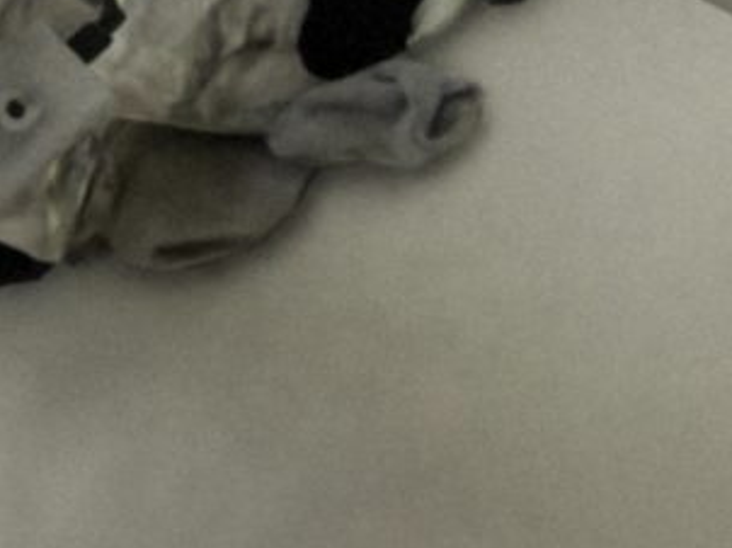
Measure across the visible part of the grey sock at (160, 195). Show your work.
Physical size ≈ 9.5 cm
Edge pixels: (87, 183), (288, 216)
Size in pixels = sqrt((288 - 87)^2 + (216 - 183)^2) = 204 px
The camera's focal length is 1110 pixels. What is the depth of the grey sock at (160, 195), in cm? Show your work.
Distance = focal length * physical size / size in pixels = 1110 * 9.5 / 204 = 51.7 cm
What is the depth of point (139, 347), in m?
0.500
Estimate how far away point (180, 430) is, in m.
0.475
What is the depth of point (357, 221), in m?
0.538
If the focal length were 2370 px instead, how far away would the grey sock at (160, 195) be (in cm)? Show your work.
Distance = focal length * physical size / size in pixels = 2370 * 9.5 / 204 = 110.4 cm
